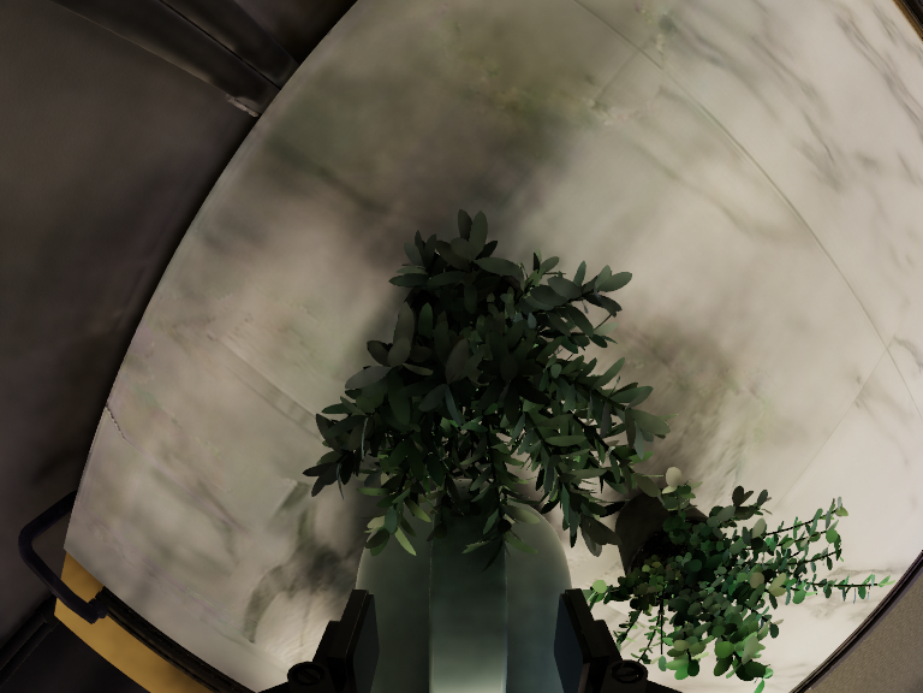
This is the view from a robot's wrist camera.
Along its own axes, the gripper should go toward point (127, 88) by 0.183 m left and 0.236 m up.
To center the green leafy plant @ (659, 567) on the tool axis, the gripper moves 0.111 m right and 0.033 m down.
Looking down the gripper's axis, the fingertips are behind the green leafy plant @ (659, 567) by 0.077 m.
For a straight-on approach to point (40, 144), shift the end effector 0.211 m left and 0.198 m up.
